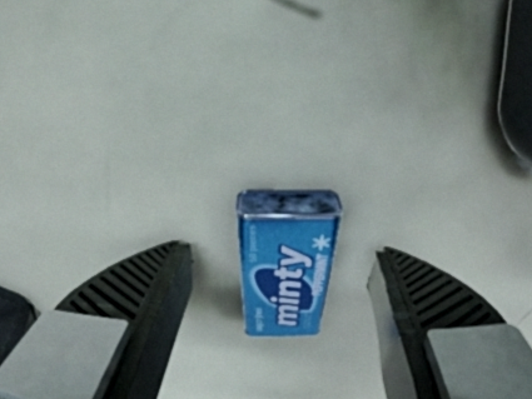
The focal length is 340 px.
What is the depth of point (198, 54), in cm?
10.4
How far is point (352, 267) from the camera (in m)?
0.158
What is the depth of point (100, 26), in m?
0.096
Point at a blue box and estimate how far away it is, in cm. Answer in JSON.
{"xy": [303, 254], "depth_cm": 13.0}
